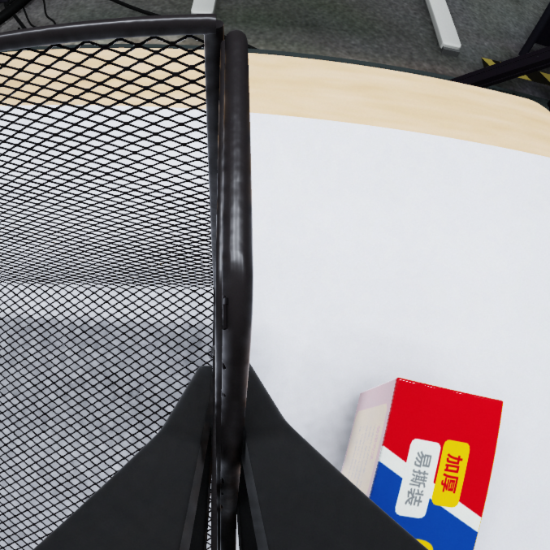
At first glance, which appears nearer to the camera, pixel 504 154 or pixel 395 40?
pixel 504 154

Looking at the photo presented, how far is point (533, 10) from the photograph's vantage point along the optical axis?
1.422m

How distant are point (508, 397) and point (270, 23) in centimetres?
126.7

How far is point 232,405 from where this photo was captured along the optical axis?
0.064 meters

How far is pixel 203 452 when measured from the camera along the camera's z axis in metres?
0.081

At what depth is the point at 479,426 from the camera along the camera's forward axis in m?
0.169

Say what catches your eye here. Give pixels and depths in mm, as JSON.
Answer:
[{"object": "black wire mesh basket", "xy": [227, 144], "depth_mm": 59}]

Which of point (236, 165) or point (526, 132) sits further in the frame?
point (526, 132)

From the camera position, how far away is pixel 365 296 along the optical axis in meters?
0.241

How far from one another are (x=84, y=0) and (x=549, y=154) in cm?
142.5

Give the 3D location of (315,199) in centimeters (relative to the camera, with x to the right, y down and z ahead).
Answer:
(2.3, -4.2, 25.8)

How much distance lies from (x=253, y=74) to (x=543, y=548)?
1.173 feet

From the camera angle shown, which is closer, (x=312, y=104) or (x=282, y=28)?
(x=312, y=104)

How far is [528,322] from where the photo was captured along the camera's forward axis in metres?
0.245

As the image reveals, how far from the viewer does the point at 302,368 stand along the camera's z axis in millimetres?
224

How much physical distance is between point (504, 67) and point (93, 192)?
3.782 ft

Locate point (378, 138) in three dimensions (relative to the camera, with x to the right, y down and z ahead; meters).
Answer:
(0.066, -0.084, 0.278)

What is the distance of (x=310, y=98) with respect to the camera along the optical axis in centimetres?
31.0
